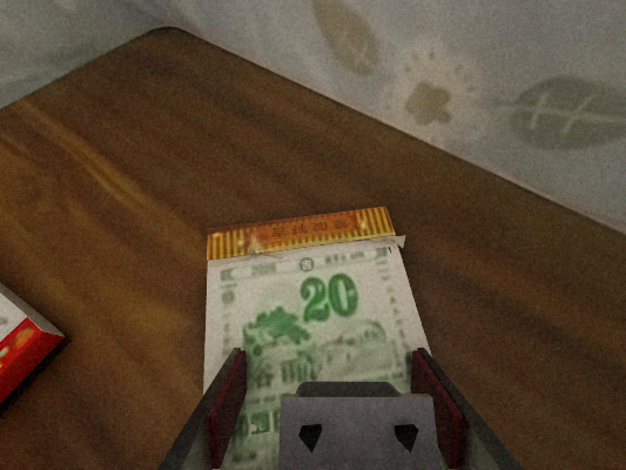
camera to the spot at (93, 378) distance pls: 15.9 centimetres
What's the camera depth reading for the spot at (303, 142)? 24.8 centimetres
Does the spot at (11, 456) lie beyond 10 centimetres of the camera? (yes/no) yes
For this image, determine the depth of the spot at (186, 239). 20.2 centimetres
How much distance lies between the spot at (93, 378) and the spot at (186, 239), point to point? 10.0 centimetres
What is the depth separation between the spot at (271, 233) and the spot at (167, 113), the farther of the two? 8.9 centimetres
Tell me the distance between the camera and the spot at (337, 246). 17.7 centimetres
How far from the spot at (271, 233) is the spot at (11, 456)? 18.4 centimetres
